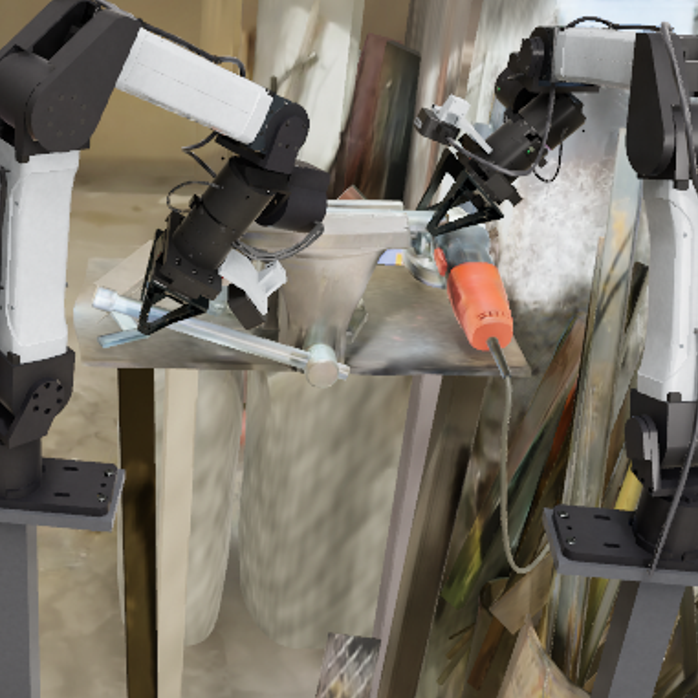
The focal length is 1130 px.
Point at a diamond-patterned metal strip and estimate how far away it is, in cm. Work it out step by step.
Pixel: (347, 684)
Edge pixels: (320, 668), (373, 679)
Size in pixels = √((373 - 320)² + (679 - 668)²) = 54 px
True size ≈ 7.7 cm
Distance from the camera = focal length × true size / size in pixels = 1130 × 7.7 / 54 = 161.1 cm
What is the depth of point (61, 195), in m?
0.95
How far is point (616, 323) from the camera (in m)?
1.53
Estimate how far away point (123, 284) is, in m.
1.48
